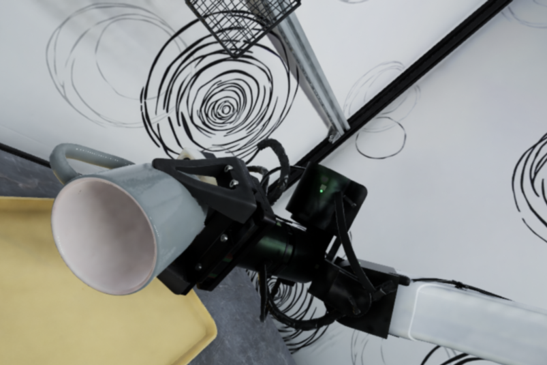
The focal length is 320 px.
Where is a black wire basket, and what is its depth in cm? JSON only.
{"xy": [283, 17], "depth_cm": 32.5}
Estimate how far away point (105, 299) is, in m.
0.39
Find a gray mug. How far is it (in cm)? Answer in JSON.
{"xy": [124, 205], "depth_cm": 27.1}
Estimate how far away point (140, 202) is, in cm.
18.9
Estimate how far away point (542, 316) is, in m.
0.27
